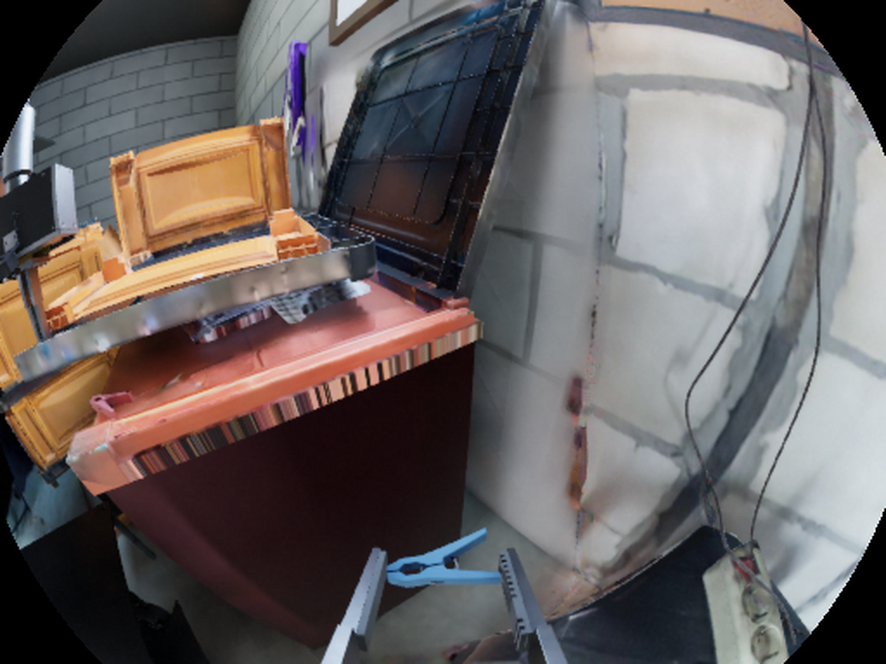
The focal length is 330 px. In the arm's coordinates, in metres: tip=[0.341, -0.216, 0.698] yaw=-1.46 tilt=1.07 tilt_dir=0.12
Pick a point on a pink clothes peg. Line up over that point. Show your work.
Pink clothes peg: pixel (101, 402)
Where the gripper would land: (443, 661)
Gap right in the image ≈ -0.297 m
Gap up in the image ≈ 0.056 m
Image right, in the arm's axes = (cos(yaw), sin(yaw)) = (cos(-1.46), sin(-1.46)) = (0.111, -0.994)
Image up, in the arm's axes = (-sin(yaw), cos(yaw)) = (0.994, 0.111)
Move = gap right × image right + gap up × image up = -0.297 × (0.111, -0.994) + 0.056 × (0.994, 0.111) = (0.023, 0.301) m
Target = tip + move = (0.341, -0.216) + (0.023, 0.301) = (0.364, 0.085) m
Length of the move = √(0.023² + 0.301²) = 0.302 m
Already lined up (within 0.02 m)? 0.302 ≥ 0.02, so no
